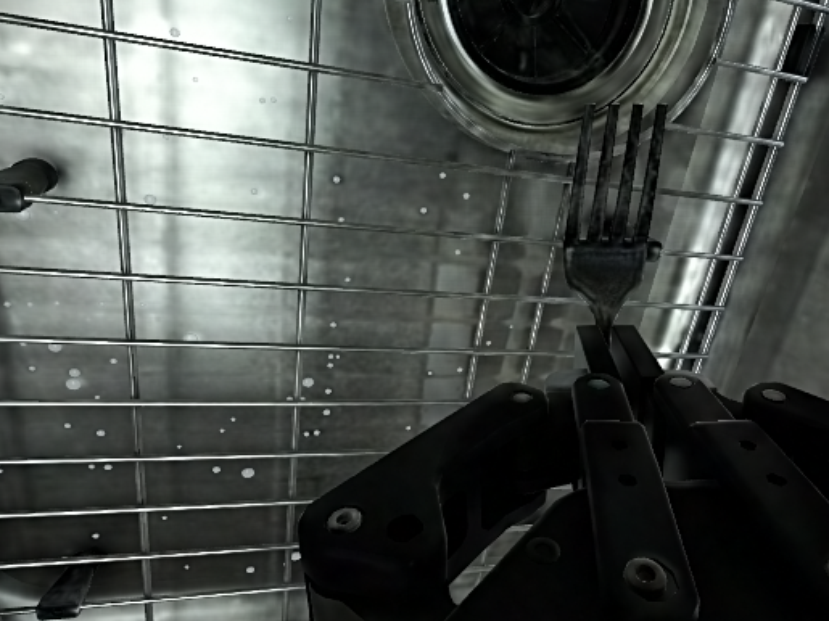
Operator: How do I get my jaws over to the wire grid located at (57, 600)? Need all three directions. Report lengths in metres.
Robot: Left by 0.226 m / down by 0.132 m / forward by 0.024 m.
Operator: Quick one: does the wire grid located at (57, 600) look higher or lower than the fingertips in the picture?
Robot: Lower.
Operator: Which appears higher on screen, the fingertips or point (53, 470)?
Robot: The fingertips.
